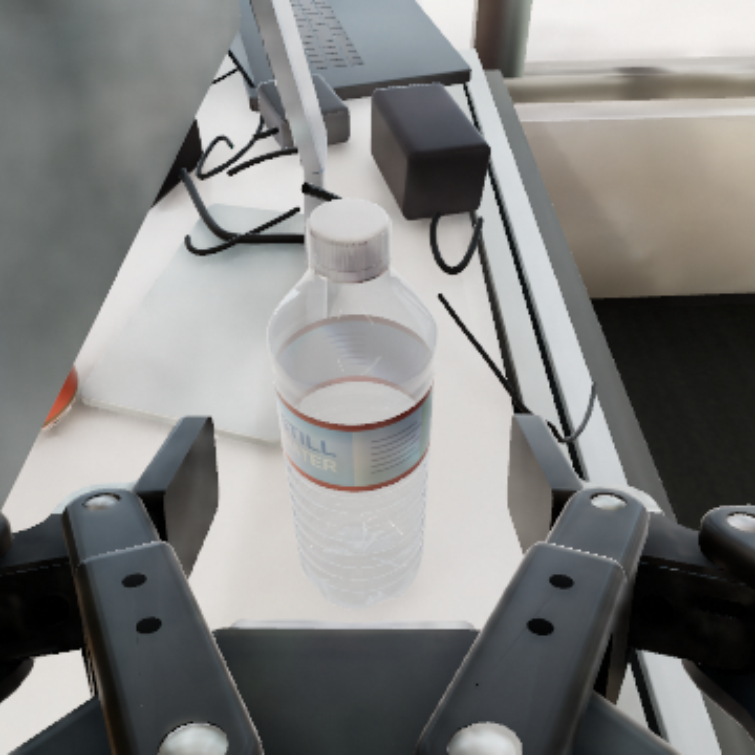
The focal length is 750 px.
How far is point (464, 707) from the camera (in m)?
0.069
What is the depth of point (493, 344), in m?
0.492
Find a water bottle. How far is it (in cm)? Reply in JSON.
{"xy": [372, 393], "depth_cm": 24.9}
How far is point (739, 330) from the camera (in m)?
1.646
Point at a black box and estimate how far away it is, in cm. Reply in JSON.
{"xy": [447, 170], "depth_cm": 57.3}
